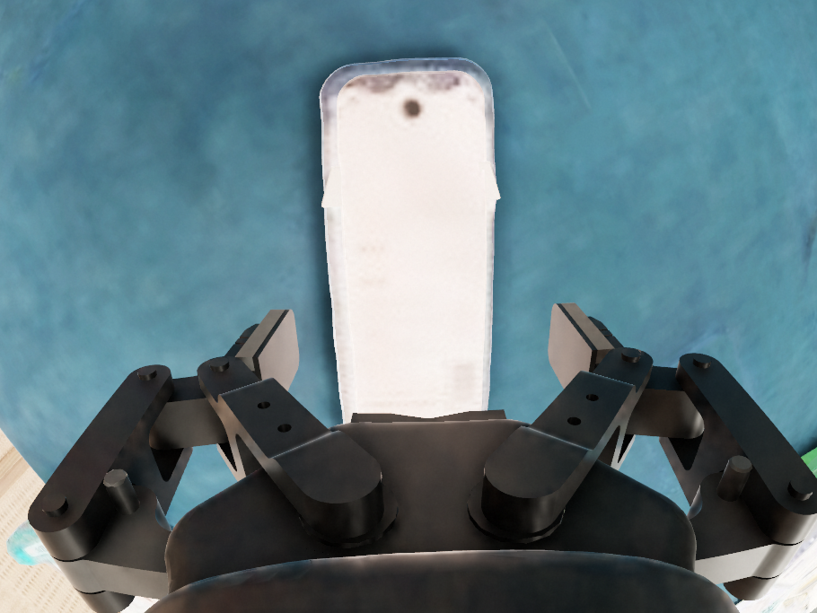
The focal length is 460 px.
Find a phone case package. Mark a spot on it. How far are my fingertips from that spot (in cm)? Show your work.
Where the fingertips would meet: pixel (423, 327), depth ~ 15.5 cm
Phone case package: pixel (433, 243), depth ~ 17.8 cm
Ahead = object depth - fingertip depth = 17.8 - 15.5 = 2.3 cm
Right of the fingertips ~ 0.5 cm
Down from the fingertips ~ -3.0 cm
Distance = sqrt(ahead**2 + right**2 + down**2) = sqrt(2.3**2 + 0.5**2 + (-3.0)**2) = 3.8 cm
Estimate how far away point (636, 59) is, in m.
0.171
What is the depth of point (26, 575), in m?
0.581
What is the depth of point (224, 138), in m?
0.182
